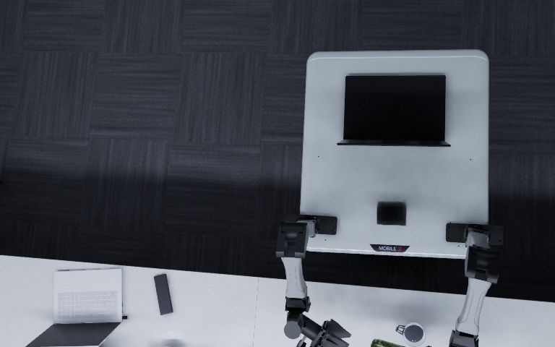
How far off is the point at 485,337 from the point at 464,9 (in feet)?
5.628

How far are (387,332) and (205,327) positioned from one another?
2.298ft

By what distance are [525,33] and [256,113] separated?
141.8 cm

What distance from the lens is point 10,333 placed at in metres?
2.510

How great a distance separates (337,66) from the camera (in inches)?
93.84

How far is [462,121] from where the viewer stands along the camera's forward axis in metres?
2.262

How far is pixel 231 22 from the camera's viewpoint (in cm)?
332.2

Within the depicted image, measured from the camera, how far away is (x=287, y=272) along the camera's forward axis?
193.1 centimetres

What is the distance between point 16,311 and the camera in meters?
2.519

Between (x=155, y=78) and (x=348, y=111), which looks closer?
(x=348, y=111)

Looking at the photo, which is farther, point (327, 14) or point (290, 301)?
point (327, 14)

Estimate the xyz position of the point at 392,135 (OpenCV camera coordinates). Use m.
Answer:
(0.436, -0.144, 2.284)

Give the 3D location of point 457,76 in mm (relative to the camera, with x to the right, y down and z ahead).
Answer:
(684, -368, 2289)

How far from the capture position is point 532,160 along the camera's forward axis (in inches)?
114.34

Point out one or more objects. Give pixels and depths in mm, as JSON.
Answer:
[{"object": "dark grey glass cup", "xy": [415, 334], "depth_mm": 2183}, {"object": "dark grey block", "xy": [158, 281], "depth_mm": 2398}]

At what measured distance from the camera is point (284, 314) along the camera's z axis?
90.29 inches

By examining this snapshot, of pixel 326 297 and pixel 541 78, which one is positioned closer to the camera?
pixel 326 297

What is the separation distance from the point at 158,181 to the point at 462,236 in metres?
1.719
